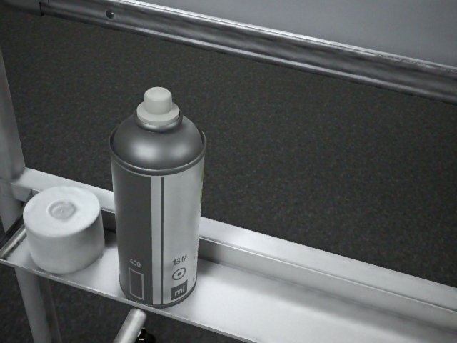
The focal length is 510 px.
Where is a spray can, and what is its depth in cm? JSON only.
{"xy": [142, 156], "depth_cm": 32.7}
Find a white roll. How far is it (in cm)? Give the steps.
Position in the image: (56, 232)
Opposite edges: (56, 186), (73, 272)
Span in the image = sqrt((73 - 56)**2 + (272 - 186)**2) = 88 px
Real span ~ 7.6 cm
Depth = focal length * real span / span in the image = 510 * 7.6 / 88 = 44.0 cm
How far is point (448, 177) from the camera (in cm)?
169.7
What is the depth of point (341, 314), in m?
0.429
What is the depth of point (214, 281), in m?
0.445
